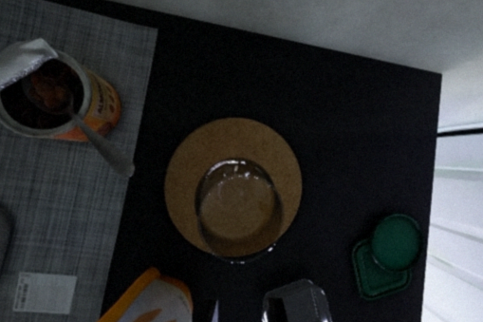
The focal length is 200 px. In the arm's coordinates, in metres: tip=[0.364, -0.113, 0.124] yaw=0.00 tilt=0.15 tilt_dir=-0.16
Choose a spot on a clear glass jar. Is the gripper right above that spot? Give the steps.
Clear glass jar: at (235, 214)
Spot straight below the gripper: (228, 219)
Error right in the picture ~ 0.009 m
Error up in the picture ~ 0.005 m
Picture right, in the arm's axes = (cos(yaw), sin(yaw)) = (cos(0.00), sin(0.00)) = (1.000, 0.000)
Picture up, in the arm's axes = (-sin(yaw), cos(yaw)) = (0.000, 1.000)
Move = error right * picture right + error up * picture up = 0.009 * (1.000, 0.000) + 0.005 * (0.000, 1.000) = (0.009, 0.005) m
Goal = tip + move = (0.364, -0.113) + (0.009, 0.005) = (0.373, -0.108) m
Distance to move = sqrt(0.009**2 + 0.005**2) = 0.010 m
Lined up (within 0.02 m)? 0.010 < 0.02, so yes
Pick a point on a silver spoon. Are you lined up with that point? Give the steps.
Silver spoon: at (119, 158)
Spot straight below the gripper: (228, 219)
Error right in the picture ~ -0.090 m
Error up in the picture ~ 0.077 m
Picture right, in the arm's axes = (cos(yaw), sin(yaw)) = (cos(0.00), sin(0.00)) = (1.000, 0.000)
Picture up, in the arm's axes = (-sin(yaw), cos(yaw)) = (0.000, 1.000)
Move = error right * picture right + error up * picture up = -0.090 * (1.000, 0.000) + 0.077 * (0.000, 1.000) = (-0.090, 0.077) m
Goal = tip + move = (0.364, -0.113) + (-0.090, 0.077) = (0.274, -0.036) m
Distance to move = sqrt((-0.090)**2 + 0.077**2) = 0.118 m
Lined up (within 0.02 m)? 0.118 >= 0.02, so no
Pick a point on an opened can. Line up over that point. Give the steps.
Opened can: at (95, 113)
Spot straight below the gripper: (228, 219)
Error right in the picture ~ -0.139 m
Error up in the picture ~ 0.122 m
Picture right, in the arm's axes = (cos(yaw), sin(yaw)) = (cos(0.00), sin(0.00)) = (1.000, 0.000)
Picture up, in the arm's axes = (-sin(yaw), cos(yaw)) = (0.000, 1.000)
Move = error right * picture right + error up * picture up = -0.139 * (1.000, 0.000) + 0.122 * (0.000, 1.000) = (-0.139, 0.122) m
Goal = tip + move = (0.364, -0.113) + (-0.139, 0.122) = (0.225, 0.009) m
Distance to move = sqrt((-0.139)**2 + 0.122**2) = 0.185 m
Already lined up (within 0.02 m)? 0.185 >= 0.02, so no
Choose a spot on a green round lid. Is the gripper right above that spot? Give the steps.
Green round lid: at (390, 237)
Spot straight below the gripper: (228, 219)
Error right in the picture ~ 0.241 m
Error up in the picture ~ -0.042 m
Picture right, in the arm's axes = (cos(yaw), sin(yaw)) = (cos(0.00), sin(0.00)) = (1.000, 0.000)
Picture up, in the arm's axes = (-sin(yaw), cos(yaw)) = (0.000, 1.000)
Move = error right * picture right + error up * picture up = 0.241 * (1.000, 0.000) + (-0.042) * (0.000, 1.000) = (0.241, -0.042) m
Goal = tip + move = (0.364, -0.113) + (0.241, -0.042) = (0.605, -0.155) m
Distance to move = sqrt(0.241**2 + (-0.042)**2) = 0.245 m
Lined up (within 0.02 m)? 0.245 >= 0.02, so no
